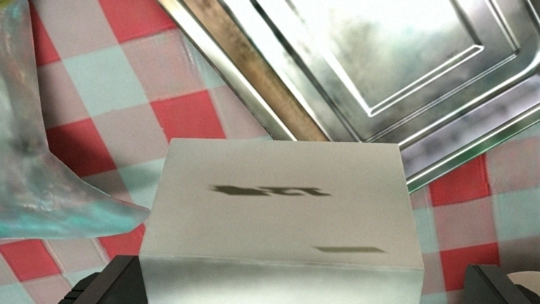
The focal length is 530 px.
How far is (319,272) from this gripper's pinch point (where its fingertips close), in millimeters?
34

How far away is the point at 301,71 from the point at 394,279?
21.5cm

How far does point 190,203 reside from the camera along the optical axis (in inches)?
5.34

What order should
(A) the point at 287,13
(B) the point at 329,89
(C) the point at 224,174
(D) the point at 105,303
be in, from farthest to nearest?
(B) the point at 329,89, (A) the point at 287,13, (C) the point at 224,174, (D) the point at 105,303

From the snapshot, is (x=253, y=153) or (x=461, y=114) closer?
(x=253, y=153)

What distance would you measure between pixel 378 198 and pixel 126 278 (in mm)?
66

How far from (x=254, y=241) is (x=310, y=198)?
2.1 centimetres

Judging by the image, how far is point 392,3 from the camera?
295 mm

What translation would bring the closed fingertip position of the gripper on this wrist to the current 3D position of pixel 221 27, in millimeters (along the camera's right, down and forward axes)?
(-37, -107, 150)

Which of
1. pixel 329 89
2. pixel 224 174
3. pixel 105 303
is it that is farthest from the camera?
pixel 329 89

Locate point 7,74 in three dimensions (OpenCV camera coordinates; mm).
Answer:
(-148, -44, 301)

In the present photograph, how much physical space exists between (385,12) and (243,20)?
8.0 cm

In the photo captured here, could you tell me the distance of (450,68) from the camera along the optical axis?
310mm

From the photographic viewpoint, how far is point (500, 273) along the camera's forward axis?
130 mm

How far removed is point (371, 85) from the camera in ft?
1.049

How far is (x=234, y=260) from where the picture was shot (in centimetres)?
11.8

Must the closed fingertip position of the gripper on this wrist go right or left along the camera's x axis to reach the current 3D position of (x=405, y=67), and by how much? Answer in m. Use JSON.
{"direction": "right", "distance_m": 0.070}

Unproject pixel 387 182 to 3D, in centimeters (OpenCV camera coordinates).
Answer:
(3.2, 0.8, 14.3)

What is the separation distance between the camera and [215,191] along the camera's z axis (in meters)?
0.140

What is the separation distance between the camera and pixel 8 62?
30.1cm

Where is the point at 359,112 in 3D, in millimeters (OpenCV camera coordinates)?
(55, -24, 328)

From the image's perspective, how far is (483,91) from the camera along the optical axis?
317mm

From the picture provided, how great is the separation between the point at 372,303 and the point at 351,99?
215 mm

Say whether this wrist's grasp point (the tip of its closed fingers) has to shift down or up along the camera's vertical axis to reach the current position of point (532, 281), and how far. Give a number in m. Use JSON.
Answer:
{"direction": "down", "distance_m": 0.047}

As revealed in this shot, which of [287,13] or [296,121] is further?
[296,121]

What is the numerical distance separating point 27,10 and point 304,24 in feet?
0.506
